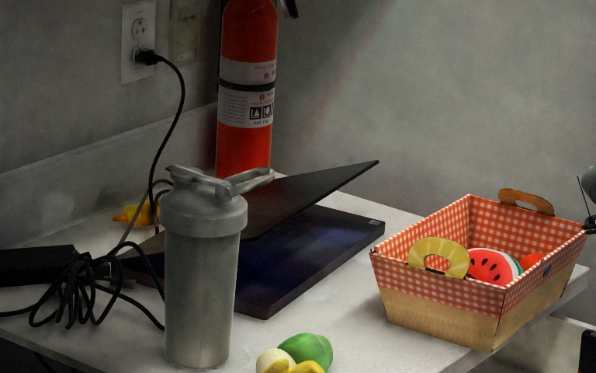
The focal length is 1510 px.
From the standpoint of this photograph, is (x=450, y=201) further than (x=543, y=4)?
Yes

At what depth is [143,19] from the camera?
215.1 cm

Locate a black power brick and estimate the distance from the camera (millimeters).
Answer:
(74, 266), 1817 millimeters

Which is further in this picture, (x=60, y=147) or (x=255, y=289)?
(x=60, y=147)

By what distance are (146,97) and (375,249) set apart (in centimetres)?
52.0

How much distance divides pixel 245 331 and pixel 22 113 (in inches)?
17.31

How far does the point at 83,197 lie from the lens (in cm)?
212.0

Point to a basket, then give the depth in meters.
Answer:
(408, 294), 1.836 meters

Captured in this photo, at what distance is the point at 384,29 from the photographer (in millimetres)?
2269

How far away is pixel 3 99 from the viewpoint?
196.4cm

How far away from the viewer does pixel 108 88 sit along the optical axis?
213.1 centimetres

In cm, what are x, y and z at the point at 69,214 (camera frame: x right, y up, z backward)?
(-31.8, -3.9, -210.4)

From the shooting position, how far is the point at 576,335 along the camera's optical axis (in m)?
2.07

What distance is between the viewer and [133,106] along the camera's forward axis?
7.178 feet

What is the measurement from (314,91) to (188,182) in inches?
28.35

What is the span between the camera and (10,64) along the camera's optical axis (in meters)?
1.96

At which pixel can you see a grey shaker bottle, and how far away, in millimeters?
(210,283), 1685 millimeters

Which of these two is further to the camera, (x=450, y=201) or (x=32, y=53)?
(x=450, y=201)

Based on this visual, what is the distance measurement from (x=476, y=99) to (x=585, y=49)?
19.3 centimetres

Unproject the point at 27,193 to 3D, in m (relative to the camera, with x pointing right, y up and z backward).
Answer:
(-0.362, -0.010, -2.023)
